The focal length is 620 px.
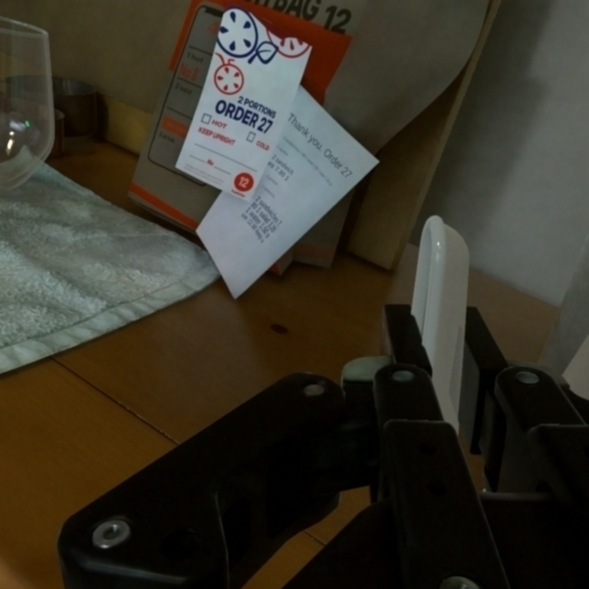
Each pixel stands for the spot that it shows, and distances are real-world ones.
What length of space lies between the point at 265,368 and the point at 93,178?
29.7 cm

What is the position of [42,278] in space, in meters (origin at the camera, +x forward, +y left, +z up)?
(0.343, 0.139, 0.009)

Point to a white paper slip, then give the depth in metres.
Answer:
(295, 184), 0.408 metres

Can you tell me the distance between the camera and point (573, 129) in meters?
0.533

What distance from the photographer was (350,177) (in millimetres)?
377

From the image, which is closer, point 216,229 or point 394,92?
point 394,92

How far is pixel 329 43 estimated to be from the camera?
39.2 centimetres

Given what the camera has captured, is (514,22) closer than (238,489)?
No

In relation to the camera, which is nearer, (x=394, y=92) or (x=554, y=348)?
(x=554, y=348)

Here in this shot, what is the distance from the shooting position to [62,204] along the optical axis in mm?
459

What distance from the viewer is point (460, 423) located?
148 mm

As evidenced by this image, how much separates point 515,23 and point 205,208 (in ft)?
1.047

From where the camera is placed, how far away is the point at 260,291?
1.362 feet

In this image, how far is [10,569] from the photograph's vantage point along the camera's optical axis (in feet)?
0.616

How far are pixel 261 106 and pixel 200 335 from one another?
17.1 cm

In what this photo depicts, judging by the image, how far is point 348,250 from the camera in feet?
1.738

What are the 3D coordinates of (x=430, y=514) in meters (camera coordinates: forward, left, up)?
(0.082, -0.018, -0.029)

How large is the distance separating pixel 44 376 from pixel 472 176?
443 millimetres
